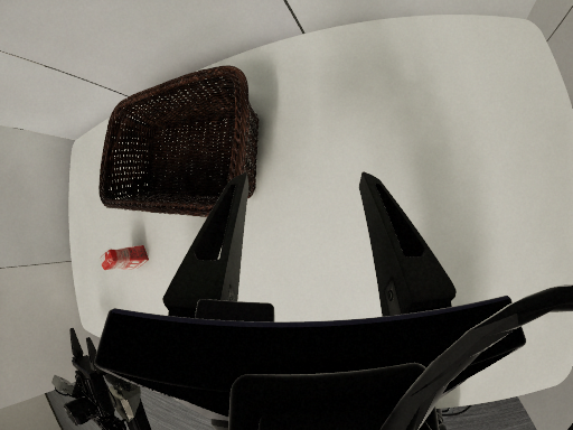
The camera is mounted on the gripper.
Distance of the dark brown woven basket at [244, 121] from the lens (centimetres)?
27.7 cm
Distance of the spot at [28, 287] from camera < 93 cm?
yes
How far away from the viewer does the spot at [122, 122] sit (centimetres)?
39.6 cm
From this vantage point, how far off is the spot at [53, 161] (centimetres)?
59.0 cm
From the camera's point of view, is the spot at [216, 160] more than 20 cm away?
yes
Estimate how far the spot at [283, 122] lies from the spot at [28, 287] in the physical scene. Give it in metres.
0.809 m
